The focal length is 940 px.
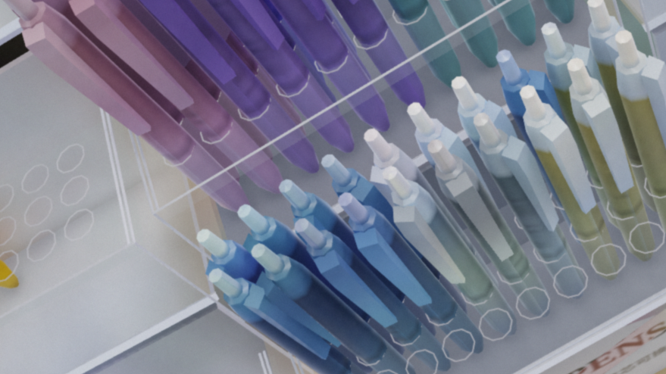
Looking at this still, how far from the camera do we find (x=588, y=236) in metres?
0.345

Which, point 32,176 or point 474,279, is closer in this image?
point 474,279

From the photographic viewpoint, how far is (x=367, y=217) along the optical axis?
11.59 inches

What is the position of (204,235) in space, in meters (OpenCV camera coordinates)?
(-0.041, 0.016, 0.303)

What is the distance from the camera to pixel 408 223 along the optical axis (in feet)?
0.960

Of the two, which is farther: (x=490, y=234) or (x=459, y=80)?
(x=490, y=234)

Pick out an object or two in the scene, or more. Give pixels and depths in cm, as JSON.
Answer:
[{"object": "purple ballpoint pen", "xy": [291, 73], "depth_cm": 31.4}, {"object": "mauve ballpoint pen", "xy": [137, 110], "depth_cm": 30.4}, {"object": "olive-yellow ballpoint pen", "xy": [646, 101], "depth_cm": 29.0}, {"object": "blue ballpoint pen", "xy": [347, 271], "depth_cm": 30.0}]

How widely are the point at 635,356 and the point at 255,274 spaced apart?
0.150 metres

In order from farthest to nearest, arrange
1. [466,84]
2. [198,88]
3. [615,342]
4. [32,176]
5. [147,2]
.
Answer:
1. [32,176]
2. [615,342]
3. [198,88]
4. [466,84]
5. [147,2]

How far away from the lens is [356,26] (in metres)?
0.309

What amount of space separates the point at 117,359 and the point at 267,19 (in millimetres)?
155

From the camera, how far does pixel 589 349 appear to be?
33.3 cm

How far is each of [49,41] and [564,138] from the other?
15.5cm

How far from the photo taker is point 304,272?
1.004 ft

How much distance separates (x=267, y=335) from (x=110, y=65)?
0.343ft

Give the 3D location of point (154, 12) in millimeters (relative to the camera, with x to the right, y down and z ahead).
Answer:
(-52, -51, 272)

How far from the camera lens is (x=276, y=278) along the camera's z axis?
300mm

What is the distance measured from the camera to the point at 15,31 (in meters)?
0.332
